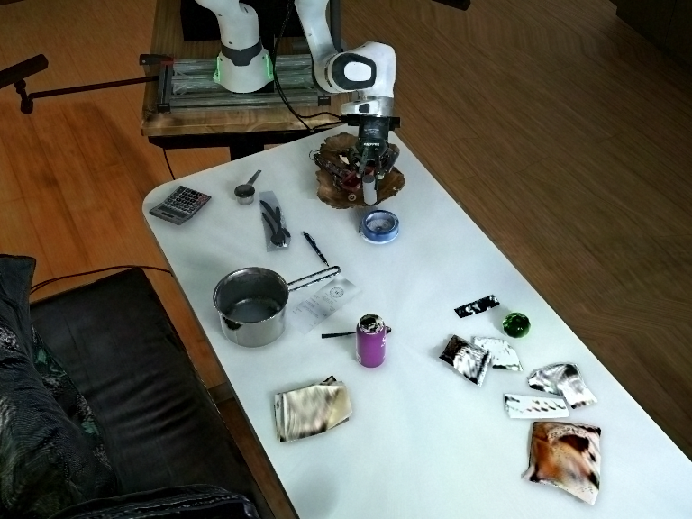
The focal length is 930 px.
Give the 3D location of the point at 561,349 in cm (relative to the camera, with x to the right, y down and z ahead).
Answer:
(49.4, 20.5, 213.8)

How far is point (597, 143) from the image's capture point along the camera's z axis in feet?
12.51

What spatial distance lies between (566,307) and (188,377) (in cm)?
142.9

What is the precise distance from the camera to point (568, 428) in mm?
1959

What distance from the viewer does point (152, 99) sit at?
2.80 m

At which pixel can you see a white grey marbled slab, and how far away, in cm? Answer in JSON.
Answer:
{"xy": [569, 374], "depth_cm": 207.0}

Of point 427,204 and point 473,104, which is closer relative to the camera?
point 427,204

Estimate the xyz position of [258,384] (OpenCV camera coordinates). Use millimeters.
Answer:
(-196, 278, 2082)

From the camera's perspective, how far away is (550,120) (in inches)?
154.62

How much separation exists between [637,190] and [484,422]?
1.91m

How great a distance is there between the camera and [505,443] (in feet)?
6.44

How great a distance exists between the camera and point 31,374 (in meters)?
2.17

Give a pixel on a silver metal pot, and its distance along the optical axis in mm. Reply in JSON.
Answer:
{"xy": [243, 313], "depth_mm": 2224}

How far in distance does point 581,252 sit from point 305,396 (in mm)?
1679

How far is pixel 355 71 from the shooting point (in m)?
2.23

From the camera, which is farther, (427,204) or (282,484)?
(427,204)

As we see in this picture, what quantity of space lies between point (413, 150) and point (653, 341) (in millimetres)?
1255

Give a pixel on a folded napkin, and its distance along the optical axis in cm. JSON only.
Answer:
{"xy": [301, 415], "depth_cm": 200.1}

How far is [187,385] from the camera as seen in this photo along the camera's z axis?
234.5 cm

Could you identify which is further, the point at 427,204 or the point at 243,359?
the point at 427,204

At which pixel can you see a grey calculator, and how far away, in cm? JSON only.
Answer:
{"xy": [180, 202], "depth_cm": 248.5}

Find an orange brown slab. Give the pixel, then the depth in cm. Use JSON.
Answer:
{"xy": [555, 456], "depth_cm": 191.0}
